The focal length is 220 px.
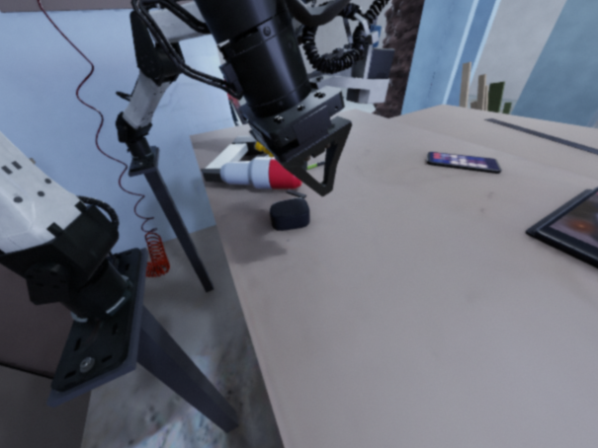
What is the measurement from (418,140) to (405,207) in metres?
0.41

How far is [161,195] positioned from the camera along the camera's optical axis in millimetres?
813

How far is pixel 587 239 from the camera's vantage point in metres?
0.37

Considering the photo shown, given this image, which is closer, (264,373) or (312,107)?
(312,107)

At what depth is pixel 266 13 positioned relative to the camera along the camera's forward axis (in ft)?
0.40

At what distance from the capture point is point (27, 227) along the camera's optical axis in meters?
0.19

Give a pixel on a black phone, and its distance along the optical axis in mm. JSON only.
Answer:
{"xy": [486, 166], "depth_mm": 564}

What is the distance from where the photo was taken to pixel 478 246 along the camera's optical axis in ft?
1.26

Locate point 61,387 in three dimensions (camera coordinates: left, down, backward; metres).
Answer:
(0.258, 0.173, -0.246)

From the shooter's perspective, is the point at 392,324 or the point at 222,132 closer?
the point at 392,324

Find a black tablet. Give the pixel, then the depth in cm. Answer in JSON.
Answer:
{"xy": [588, 235], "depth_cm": 37.5}

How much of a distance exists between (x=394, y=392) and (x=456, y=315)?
0.423 feet

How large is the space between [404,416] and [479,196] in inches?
17.83

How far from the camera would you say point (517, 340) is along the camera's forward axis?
0.919 feet

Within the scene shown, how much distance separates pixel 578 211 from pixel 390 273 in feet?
1.25

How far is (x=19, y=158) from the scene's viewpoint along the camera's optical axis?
0.619 feet

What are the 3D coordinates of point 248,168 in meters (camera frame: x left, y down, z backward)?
(0.124, -0.140, -0.505)

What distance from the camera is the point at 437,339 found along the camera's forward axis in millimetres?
283
